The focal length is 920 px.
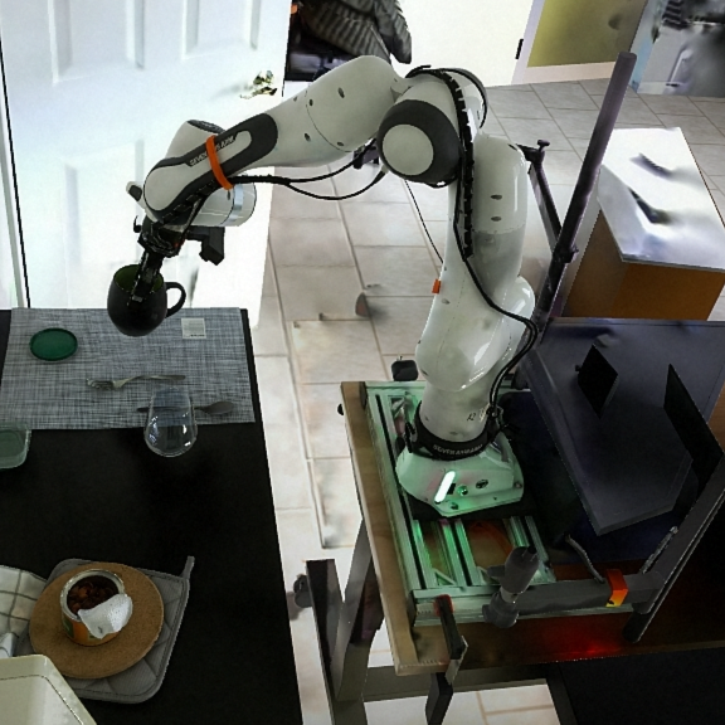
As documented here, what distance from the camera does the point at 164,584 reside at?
140.6 centimetres

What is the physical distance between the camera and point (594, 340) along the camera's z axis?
1800 millimetres

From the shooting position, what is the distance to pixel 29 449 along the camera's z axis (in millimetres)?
1573

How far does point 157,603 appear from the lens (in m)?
1.37

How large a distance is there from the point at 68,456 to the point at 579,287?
79.11 inches

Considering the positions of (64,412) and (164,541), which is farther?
(64,412)

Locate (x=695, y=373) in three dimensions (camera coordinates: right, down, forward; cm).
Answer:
(64.5, 2.0, 177.2)

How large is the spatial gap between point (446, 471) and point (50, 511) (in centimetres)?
63.7

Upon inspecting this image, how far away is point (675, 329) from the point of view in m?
1.87

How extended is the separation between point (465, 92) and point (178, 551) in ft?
2.71

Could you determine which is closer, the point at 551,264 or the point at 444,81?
the point at 444,81

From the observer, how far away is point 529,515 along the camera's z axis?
1.59 m

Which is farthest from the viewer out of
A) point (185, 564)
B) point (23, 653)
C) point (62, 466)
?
point (62, 466)

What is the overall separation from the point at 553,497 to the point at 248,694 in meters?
0.60

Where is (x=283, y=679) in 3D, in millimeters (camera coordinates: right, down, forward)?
(-112, 451, 1334)

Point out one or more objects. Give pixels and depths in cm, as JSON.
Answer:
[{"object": "round green disc", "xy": [45, 345], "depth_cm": 175.7}, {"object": "clear stemless glass", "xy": [176, 432], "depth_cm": 154.4}, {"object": "grey pot holder", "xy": [175, 599], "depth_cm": 139.2}, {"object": "open can", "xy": [83, 631], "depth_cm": 127.9}, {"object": "dark mug", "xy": [122, 317], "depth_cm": 161.7}]

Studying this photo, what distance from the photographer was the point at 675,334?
185.4 cm

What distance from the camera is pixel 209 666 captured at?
1332mm
